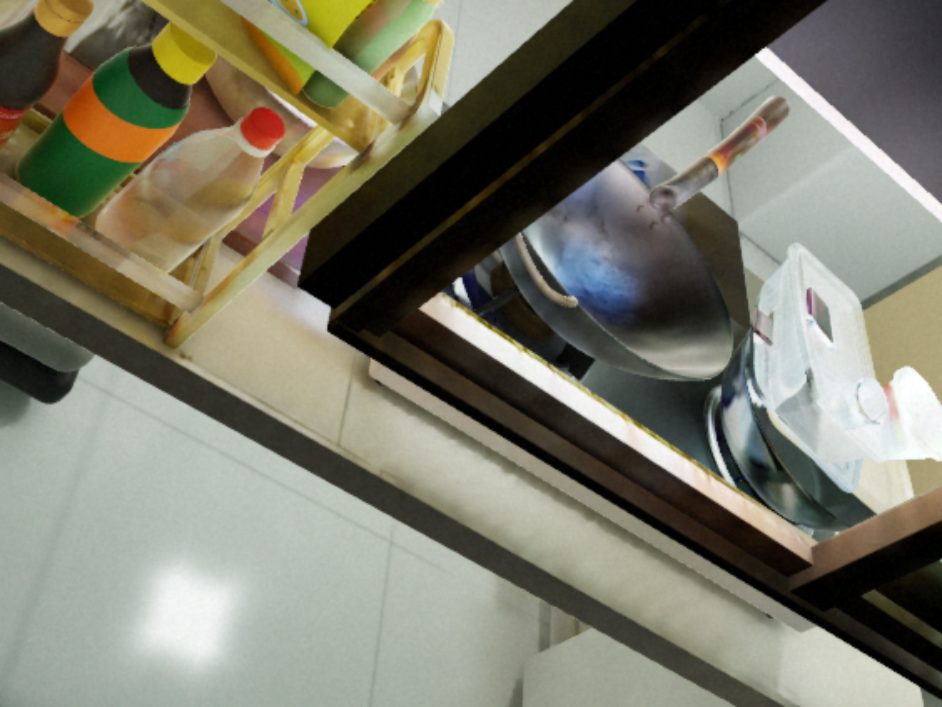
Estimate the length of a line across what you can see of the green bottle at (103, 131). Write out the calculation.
Actual size ≈ 7.8 cm
Edges: (70, 98), (138, 166)
Apparent size = √((138 - 70)² + (166 - 98)²) = 96 px
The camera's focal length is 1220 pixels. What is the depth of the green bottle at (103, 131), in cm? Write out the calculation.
Depth = focal length × actual size / apparent size = 1220 × 7.8 / 96 = 99.1 cm
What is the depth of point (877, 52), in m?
0.901
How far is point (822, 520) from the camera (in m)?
1.390
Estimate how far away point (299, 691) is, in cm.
194.4
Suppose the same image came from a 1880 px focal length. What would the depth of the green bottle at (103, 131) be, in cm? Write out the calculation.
Depth = focal length × actual size / apparent size = 1880 × 7.8 / 96 = 152.8 cm
